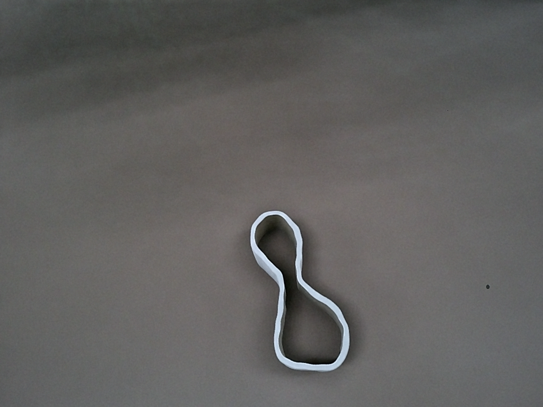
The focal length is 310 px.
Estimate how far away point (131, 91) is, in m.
0.222
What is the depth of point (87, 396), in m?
0.128
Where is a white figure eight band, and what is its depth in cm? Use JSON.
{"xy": [265, 221], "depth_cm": 14.5}
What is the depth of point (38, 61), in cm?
25.6
